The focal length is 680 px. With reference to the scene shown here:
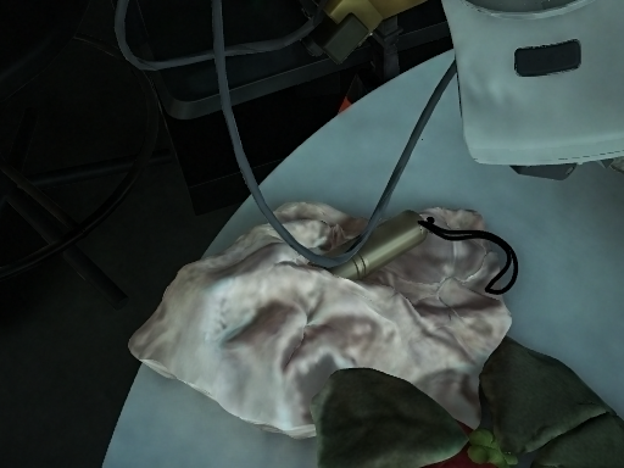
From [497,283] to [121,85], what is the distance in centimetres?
150.1

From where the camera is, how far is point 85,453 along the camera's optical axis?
1175 millimetres

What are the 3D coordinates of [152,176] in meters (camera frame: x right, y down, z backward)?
(-0.365, -0.133, -1.559)

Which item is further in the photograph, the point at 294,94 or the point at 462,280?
the point at 294,94

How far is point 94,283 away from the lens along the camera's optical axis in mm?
1325

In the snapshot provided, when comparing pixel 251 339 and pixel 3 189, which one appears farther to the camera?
pixel 3 189

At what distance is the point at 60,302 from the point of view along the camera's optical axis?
4.478 feet

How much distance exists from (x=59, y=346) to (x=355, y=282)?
106.9 cm

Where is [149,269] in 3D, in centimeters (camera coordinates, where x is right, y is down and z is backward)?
(-33.5, 7.4, -140.1)

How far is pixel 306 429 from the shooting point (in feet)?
1.22

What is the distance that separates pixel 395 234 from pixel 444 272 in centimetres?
4.3

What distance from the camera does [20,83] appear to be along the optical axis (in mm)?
948

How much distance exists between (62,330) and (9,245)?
0.882ft

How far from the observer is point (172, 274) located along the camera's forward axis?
4.563 feet

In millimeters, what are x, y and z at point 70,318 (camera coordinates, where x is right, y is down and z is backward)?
(-477, 167, -1341)

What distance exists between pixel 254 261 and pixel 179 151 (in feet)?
3.13

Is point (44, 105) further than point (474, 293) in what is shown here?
Yes

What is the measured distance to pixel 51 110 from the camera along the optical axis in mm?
1715

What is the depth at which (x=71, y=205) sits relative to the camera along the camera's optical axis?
4.986 ft

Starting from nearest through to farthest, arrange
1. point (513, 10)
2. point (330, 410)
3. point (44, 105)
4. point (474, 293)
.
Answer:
point (513, 10), point (330, 410), point (474, 293), point (44, 105)

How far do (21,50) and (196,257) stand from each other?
0.58m

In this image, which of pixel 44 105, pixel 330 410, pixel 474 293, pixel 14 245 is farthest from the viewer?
pixel 44 105

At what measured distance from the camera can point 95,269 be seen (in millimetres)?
1334
